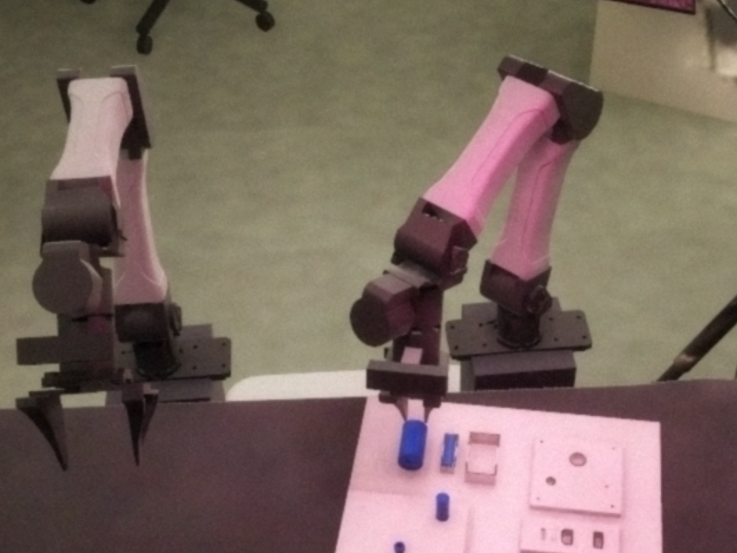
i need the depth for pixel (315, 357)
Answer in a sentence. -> From where the picture was taken, pixel (315, 357) is about 2.67 m away.
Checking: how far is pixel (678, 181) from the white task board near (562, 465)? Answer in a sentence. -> The real-world distance between pixel (678, 181) and the white task board near (562, 465) is approximately 1.74 m.
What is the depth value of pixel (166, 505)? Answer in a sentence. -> The distance between the lens and pixel (166, 505) is 1.49 m.
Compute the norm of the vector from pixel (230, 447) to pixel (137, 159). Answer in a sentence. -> A straight line from pixel (230, 447) to pixel (137, 159) would be 0.39 m long.
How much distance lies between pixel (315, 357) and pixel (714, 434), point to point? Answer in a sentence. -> Between pixel (315, 357) and pixel (714, 434), the distance is 1.27 m.
